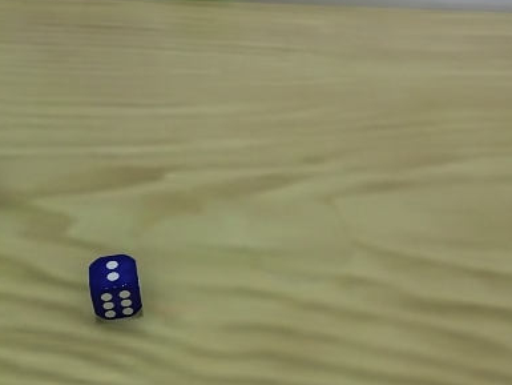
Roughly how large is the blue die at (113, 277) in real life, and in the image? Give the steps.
True size ≈ 1.6 cm
Endpoints: (110, 255), (119, 318)
Size in the image = √((119 − 110)² + (318 − 255)²) = 64 px
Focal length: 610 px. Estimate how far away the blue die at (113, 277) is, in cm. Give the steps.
Depth = focal length × true size ÷ size in the image = 610 × 1.6 ÷ 64 = 15.2 cm
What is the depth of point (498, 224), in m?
0.185
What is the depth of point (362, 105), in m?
0.235
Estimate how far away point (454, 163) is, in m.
0.208
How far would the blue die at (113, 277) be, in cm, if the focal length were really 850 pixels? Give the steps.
Depth = focal length × true size ÷ size in the image = 850 × 1.6 ÷ 64 = 21.2 cm
